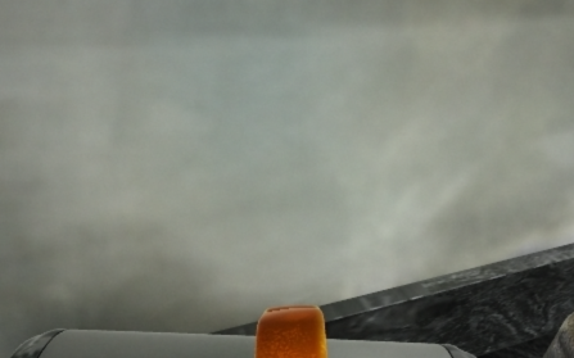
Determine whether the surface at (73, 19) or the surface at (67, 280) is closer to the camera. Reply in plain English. For the surface at (73, 19) versus the surface at (67, 280), closer to the camera is the surface at (73, 19).
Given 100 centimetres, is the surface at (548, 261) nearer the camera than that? Yes.
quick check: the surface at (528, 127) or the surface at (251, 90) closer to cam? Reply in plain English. Of the surface at (528, 127) and the surface at (251, 90), the camera is closer to the surface at (251, 90).
